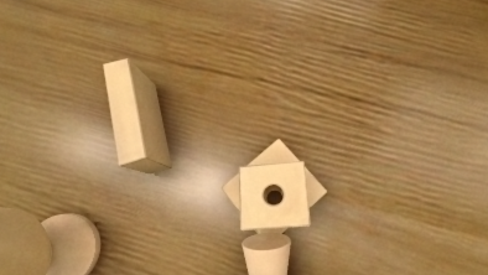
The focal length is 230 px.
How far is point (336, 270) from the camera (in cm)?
13.3
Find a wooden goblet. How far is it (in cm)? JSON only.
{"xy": [6, 252], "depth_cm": 8.7}
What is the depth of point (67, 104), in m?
0.153
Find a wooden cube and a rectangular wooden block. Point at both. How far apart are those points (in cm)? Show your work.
Wooden cube: at (255, 198), depth ~ 10.2 cm
Rectangular wooden block: at (125, 77), depth ~ 12.5 cm
Offset in the image plane ~ 9.7 cm
Depth offset = 12.5 - 10.2 = 2.3 cm
Distance = sqrt(offset in the image plane**2 + depth offset**2) = sqrt(9.7**2 + 2.3**2) = 10.0 cm
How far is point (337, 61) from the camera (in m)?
0.160
